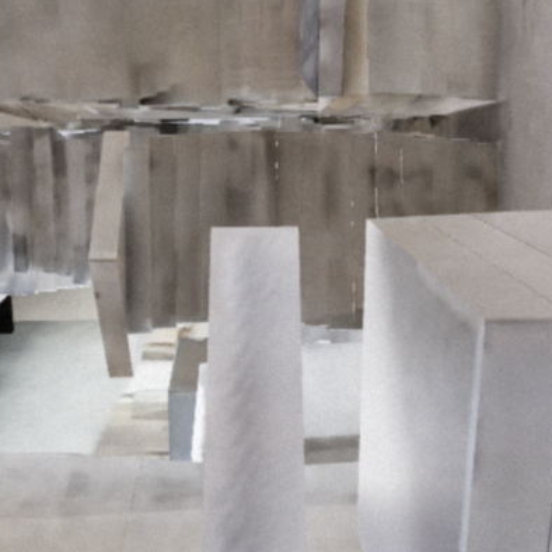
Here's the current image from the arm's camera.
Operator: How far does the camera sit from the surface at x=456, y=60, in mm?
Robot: 453 mm
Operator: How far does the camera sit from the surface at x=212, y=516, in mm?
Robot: 118 mm
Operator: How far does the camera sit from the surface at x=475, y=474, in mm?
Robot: 138 mm
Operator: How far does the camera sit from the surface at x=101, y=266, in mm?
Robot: 416 mm
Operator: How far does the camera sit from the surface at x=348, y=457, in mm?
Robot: 582 mm
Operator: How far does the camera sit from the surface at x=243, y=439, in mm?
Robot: 123 mm
